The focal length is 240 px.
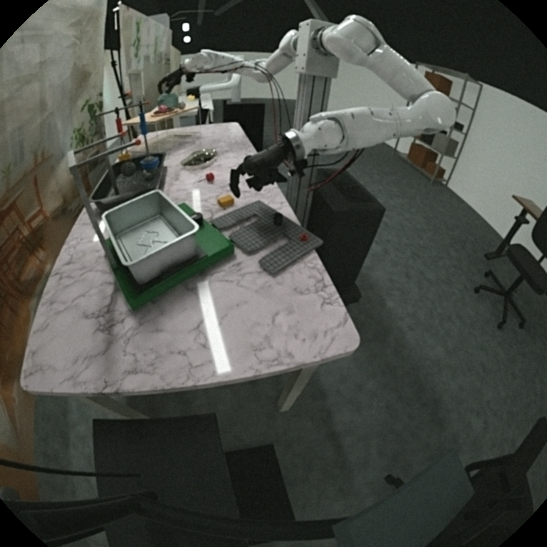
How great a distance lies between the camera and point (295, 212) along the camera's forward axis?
3.396 ft

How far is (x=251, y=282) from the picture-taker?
1.617 ft

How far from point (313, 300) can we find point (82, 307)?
19.33 inches

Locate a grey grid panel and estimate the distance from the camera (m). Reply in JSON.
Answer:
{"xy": [267, 232], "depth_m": 0.591}

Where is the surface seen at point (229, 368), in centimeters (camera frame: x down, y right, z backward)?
(15.3, -7.0, -36.7)

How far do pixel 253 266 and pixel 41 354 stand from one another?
1.673 feet

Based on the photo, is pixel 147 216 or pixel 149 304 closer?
pixel 149 304

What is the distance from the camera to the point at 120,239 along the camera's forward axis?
506mm

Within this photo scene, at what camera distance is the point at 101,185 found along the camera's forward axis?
2.233 ft

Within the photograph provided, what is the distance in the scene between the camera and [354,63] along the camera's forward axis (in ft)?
1.482

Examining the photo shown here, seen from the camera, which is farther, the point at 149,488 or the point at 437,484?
the point at 149,488

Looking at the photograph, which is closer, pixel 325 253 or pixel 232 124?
pixel 325 253

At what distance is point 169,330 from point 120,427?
0.246 m

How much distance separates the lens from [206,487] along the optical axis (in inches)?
11.97

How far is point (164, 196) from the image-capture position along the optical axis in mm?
517

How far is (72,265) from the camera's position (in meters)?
0.485

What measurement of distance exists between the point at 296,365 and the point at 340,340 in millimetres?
94

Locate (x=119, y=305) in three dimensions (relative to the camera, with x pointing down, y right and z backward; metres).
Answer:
(0.066, -0.313, -0.424)

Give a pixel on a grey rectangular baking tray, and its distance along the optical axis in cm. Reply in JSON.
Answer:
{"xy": [155, 246], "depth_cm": 49.4}
